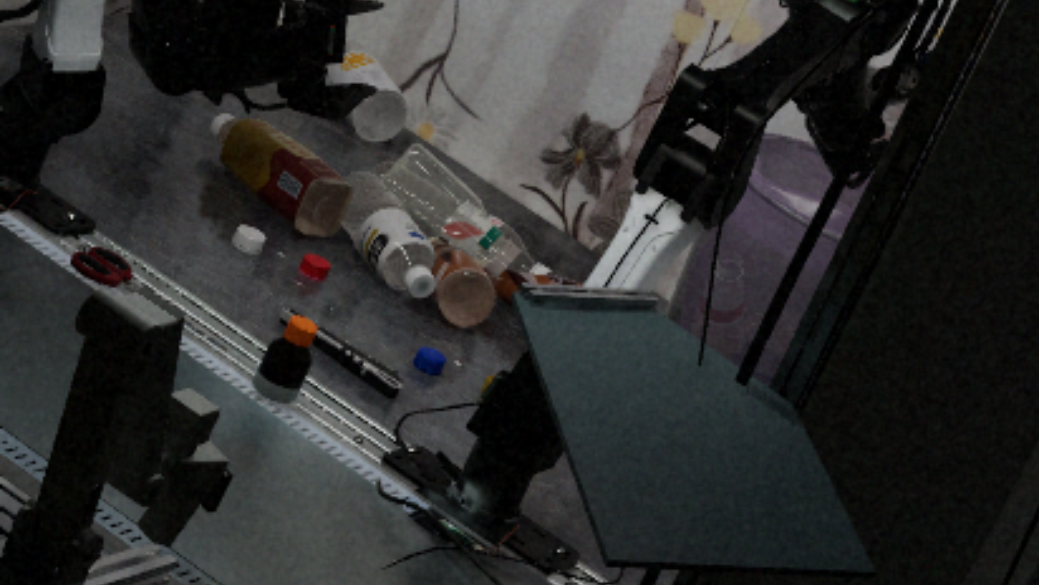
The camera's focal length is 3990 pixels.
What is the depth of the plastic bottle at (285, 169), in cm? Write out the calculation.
Actual span ~ 7.3 cm
Opposite edges: (262, 201), (303, 146)
Span in pixels = sqrt((303 - 262)**2 + (201 - 146)**2) = 69 px
Distance from the camera = focal length * actual span / span in pixels = 3990 * 7.3 / 69 = 422.1 cm
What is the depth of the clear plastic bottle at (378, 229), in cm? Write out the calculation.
Actual span ~ 6.5 cm
Opposite edges: (355, 247), (405, 210)
Span in pixels = sqrt((405 - 355)**2 + (247 - 210)**2) = 62 px
Distance from the camera = focal length * actual span / span in pixels = 3990 * 6.5 / 62 = 418.3 cm
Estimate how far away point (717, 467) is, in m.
3.10
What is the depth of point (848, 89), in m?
3.95
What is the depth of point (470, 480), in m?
3.71
